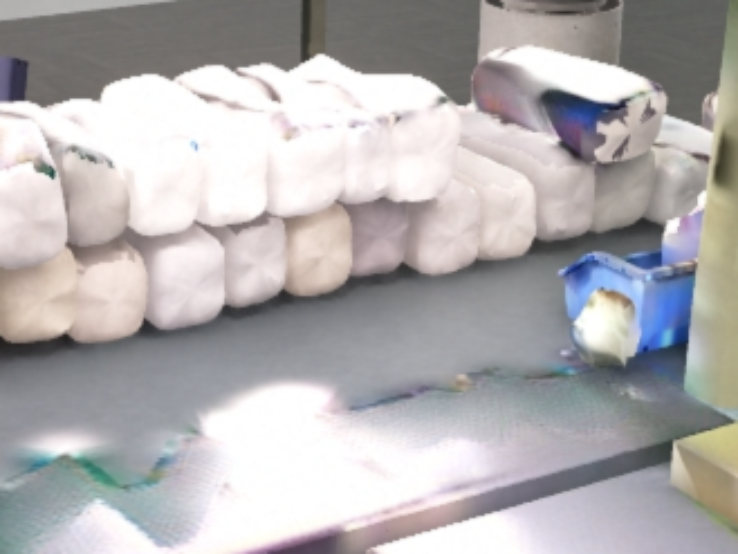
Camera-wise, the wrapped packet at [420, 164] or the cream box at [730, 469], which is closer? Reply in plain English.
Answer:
It's the cream box.
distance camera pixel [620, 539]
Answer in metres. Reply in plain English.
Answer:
Around 1.18 m.
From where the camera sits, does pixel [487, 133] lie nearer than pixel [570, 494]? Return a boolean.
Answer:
False
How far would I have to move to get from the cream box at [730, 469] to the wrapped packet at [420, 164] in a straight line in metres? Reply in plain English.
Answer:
They're about 0.43 m apart.
